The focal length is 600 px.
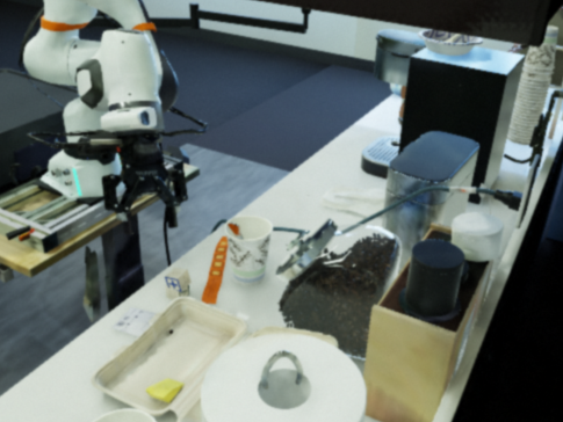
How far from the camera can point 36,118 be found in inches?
63.69

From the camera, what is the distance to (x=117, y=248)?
1639 mm

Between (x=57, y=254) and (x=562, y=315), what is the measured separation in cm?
199.2

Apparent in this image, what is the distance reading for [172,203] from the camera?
3.530ft

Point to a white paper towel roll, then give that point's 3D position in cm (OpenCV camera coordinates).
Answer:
[276, 383], at (-0.4, 15.0, 52.0)

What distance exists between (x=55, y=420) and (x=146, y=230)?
2.097 m

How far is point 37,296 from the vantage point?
248.6 cm

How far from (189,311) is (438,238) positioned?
44.6 cm

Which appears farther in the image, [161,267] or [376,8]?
[161,267]

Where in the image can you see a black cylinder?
(431, 259)

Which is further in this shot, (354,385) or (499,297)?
(499,297)

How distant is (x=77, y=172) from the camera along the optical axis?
5.032 ft

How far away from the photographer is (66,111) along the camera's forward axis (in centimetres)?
148.4

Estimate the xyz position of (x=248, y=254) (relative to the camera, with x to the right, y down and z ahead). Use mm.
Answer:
(-58, 80, 1093)

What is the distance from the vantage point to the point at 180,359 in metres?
0.970

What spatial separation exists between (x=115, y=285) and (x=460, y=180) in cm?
100.9

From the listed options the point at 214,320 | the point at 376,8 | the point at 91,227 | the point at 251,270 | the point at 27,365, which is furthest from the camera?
the point at 27,365

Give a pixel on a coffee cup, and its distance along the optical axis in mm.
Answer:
(245, 256), 1097 mm

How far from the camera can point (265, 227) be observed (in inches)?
44.88

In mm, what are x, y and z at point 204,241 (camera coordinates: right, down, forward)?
(-160, 65, 1272)
